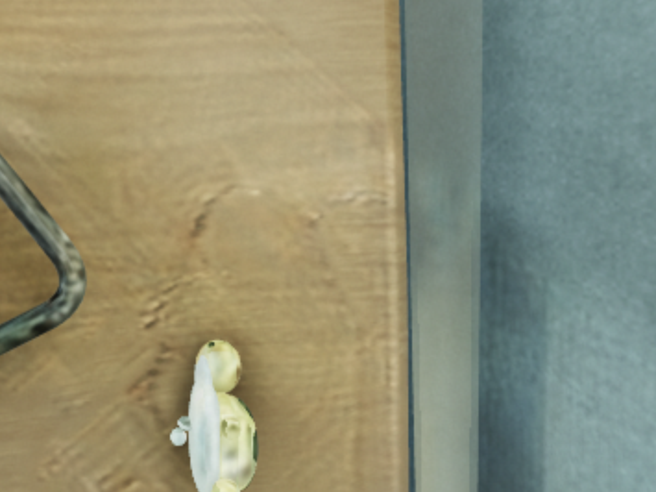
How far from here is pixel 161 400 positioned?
0.731ft

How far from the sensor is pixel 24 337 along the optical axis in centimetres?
16.0

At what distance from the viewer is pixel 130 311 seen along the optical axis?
214 millimetres

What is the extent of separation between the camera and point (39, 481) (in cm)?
21.0

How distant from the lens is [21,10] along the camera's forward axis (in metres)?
0.183

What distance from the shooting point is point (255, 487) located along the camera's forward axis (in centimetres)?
24.1

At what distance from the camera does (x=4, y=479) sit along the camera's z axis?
20.5 cm

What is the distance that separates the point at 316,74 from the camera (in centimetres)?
22.6
